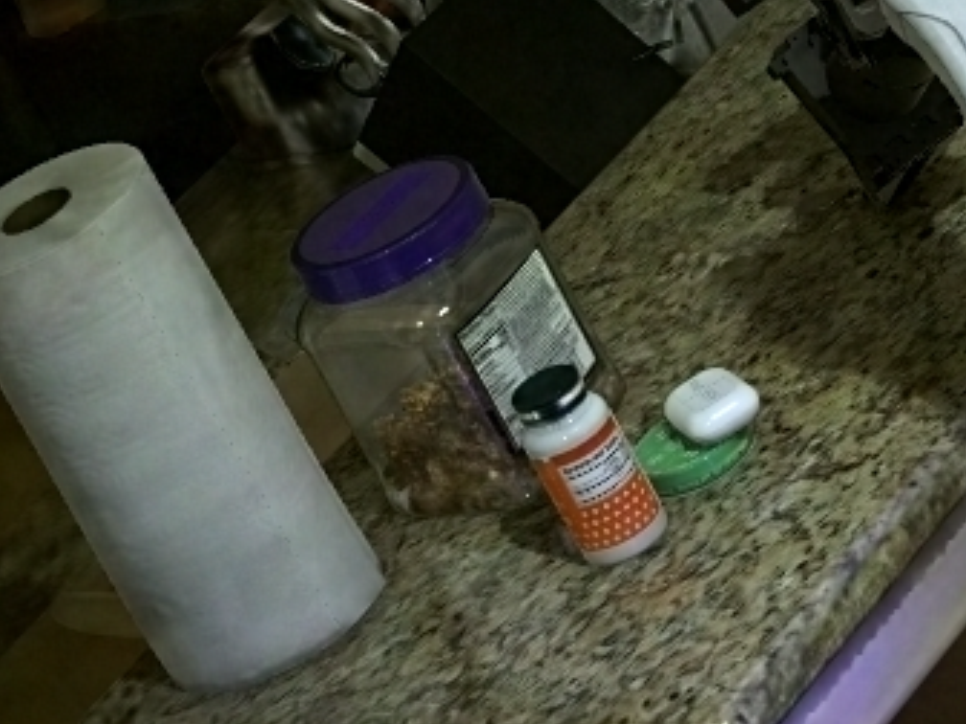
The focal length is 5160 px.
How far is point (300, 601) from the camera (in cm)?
283.7
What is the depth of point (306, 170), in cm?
380.6
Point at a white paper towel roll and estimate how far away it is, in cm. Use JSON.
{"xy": [176, 484], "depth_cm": 279.6}
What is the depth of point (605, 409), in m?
2.767
